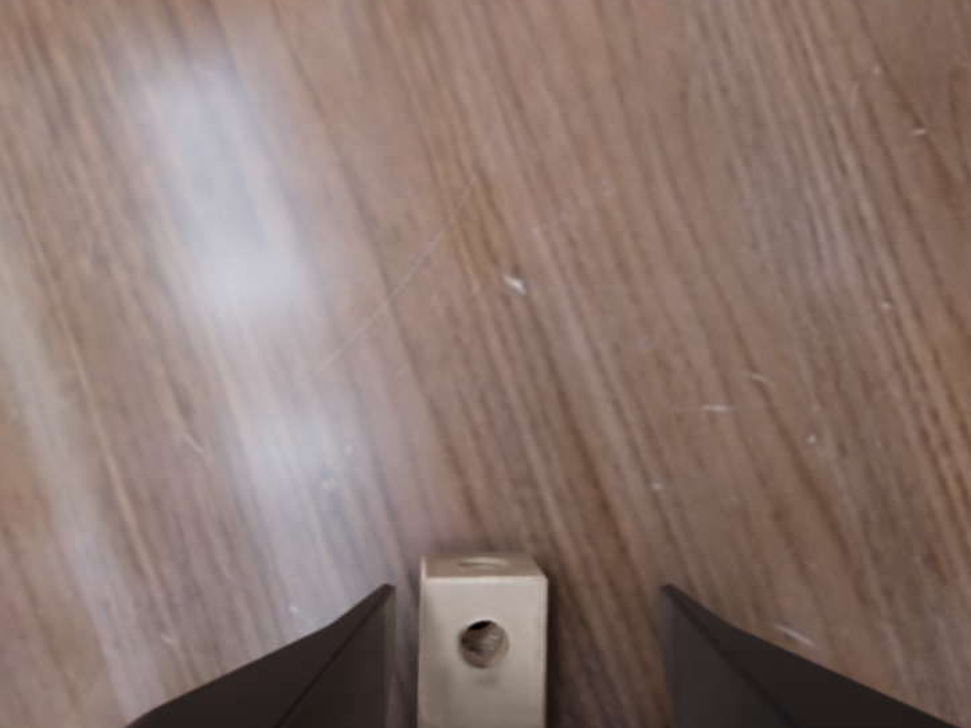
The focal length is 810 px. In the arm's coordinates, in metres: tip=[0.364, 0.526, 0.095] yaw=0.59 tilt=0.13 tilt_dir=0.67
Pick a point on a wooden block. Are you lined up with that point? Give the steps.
Wooden block: at (459, 683)
Where the gripper would land: (511, 581)
Gap right in the image ≈ -0.013 m
Gap up in the image ≈ -0.023 m
Image right, in the arm's axes = (cos(yaw), sin(yaw)) = (cos(0.59), sin(0.59)) = (0.831, 0.556)
Image up, in the arm's axes = (-sin(yaw), cos(yaw)) = (-0.556, 0.831)
Move = gap right × image right + gap up × image up = -0.013 × (0.831, 0.556) + (-0.023) × (-0.556, 0.831) = (0.002, -0.026) m
New position = tip + move = (0.364, 0.526) + (0.002, -0.026) = (0.366, 0.500) m
Length of the move = √(0.002² + (-0.026)²) = 0.026 m
Lined up (within 0.02 m)? 0.026 ≥ 0.02, so no
